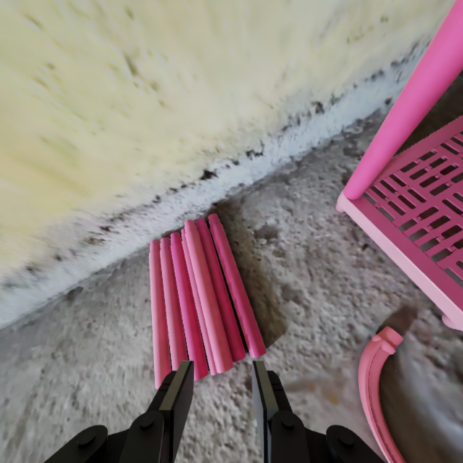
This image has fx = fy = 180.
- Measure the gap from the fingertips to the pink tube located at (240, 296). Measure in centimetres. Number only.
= 18.3
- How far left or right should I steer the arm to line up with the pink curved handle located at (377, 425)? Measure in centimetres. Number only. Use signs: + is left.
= -17.3
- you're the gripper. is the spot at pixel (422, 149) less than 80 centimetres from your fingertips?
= yes
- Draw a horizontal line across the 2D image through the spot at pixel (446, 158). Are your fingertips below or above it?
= below
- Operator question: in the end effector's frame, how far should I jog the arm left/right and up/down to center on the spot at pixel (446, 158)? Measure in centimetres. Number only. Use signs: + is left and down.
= -30.6, -20.5
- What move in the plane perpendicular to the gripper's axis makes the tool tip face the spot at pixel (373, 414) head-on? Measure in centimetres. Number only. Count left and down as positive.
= -17.1, 11.3
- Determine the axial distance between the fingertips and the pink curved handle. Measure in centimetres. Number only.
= 11.4
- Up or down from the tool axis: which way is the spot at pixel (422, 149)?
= up
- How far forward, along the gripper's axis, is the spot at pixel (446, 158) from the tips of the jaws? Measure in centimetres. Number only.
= 12.7
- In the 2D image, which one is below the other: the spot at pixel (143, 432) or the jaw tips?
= the spot at pixel (143, 432)
